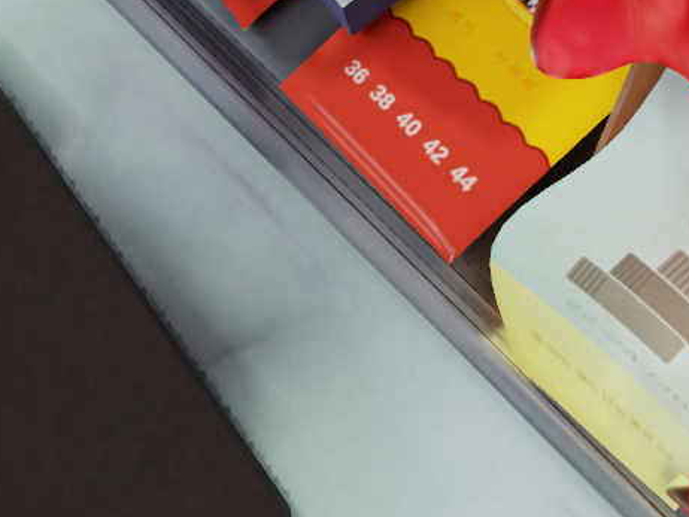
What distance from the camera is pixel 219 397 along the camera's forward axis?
673 mm

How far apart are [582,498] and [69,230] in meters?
0.292

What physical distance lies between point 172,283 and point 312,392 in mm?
94

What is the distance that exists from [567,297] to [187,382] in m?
0.273

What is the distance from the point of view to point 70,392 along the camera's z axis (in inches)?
26.35

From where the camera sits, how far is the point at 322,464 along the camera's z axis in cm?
65.9

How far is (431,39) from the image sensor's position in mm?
505

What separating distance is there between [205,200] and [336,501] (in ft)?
0.557

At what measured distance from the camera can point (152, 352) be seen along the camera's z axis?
0.665m

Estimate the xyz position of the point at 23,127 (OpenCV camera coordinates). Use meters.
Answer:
(-0.173, -0.071, 0.702)

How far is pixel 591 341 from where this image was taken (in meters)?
0.444

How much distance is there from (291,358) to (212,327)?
0.045 metres

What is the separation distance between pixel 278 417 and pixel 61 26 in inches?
9.82

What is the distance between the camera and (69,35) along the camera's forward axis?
0.719 metres

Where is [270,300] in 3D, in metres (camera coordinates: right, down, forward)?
(-0.038, 0.021, 0.676)

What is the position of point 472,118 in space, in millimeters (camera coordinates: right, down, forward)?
(48, -53, 493)

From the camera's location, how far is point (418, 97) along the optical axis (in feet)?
1.642

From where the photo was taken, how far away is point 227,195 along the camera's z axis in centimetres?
68.9
